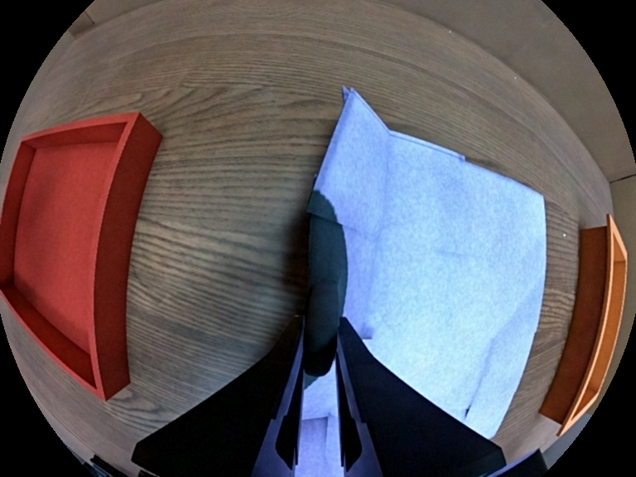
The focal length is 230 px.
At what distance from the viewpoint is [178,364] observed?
0.130m

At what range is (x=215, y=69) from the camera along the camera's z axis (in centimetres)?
15.3

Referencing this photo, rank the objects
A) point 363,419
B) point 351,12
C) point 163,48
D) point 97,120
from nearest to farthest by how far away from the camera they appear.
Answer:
point 363,419
point 97,120
point 163,48
point 351,12

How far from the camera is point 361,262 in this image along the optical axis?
0.128 m

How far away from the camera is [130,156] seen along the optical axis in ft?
0.364

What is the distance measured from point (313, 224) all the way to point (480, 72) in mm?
328

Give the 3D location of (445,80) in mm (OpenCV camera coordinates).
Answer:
(141, -174, 177)

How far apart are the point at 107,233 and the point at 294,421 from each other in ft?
0.506

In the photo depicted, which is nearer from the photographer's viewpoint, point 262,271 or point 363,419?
point 363,419

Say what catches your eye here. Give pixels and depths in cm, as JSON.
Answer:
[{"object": "red container", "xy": [88, 257], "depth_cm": 12.3}]

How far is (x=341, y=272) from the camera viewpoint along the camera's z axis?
4.02 inches

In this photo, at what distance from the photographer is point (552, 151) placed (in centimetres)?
19.7

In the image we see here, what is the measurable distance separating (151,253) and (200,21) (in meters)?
0.281

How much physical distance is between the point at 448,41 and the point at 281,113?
278 mm

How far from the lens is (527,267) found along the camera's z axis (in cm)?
15.2

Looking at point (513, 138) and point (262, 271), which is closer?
point (262, 271)

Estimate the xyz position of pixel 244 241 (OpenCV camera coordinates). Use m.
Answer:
(-0.048, 0.002, 0.143)

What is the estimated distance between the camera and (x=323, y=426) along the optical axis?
0.409ft
